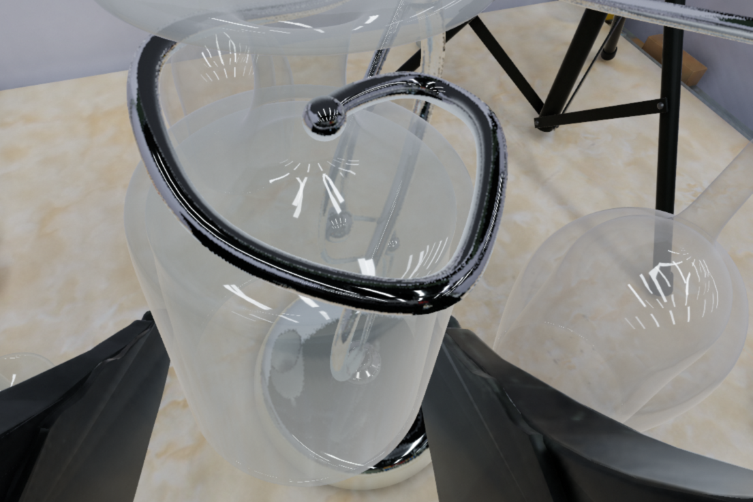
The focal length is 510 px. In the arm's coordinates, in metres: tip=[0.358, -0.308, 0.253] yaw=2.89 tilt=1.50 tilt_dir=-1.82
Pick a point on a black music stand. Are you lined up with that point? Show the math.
Black music stand: at (577, 53)
Spot straight below the gripper: (313, 495)
Gap right in the picture: about 0.238 m
Gap up in the picture: about 0.342 m
Picture right, in the arm's axes = (cos(yaw), sin(yaw)) = (cos(2.89), sin(2.89)) = (-0.969, 0.249)
Picture up, in the arm's axes = (-sin(yaw), cos(yaw)) = (-0.249, -0.969)
Move = gap right * picture right + gap up * picture up = 0.238 * (-0.969, 0.249) + 0.342 * (-0.249, -0.969) = (-0.316, -0.272) m
Target = tip + move = (0.358, -0.308) + (-0.316, -0.272) = (0.042, -0.580) m
Distance to move = sqrt((-0.316)^2 + (-0.272)^2) = 0.417 m
Lined up (within 0.02 m)? 0.417 >= 0.02, so no
